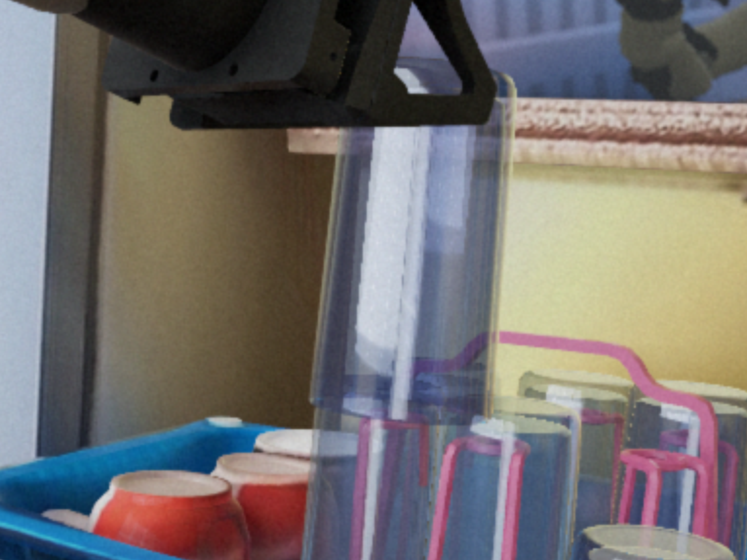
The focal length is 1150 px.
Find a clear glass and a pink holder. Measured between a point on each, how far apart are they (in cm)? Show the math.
Clear glass: at (420, 221), depth ≈ 39.1 cm
Pink holder: at (708, 418), depth ≈ 51.9 cm
Gap across the image ≈ 15.4 cm
Depth gap = 51.9 − 39.1 = 12.8 cm
Straight-line distance = √(gap across the image² + depth gap²) = √(15.4² + 12.8²) = 20.0 cm
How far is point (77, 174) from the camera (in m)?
0.675
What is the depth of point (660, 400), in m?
0.529
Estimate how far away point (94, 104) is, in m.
0.682
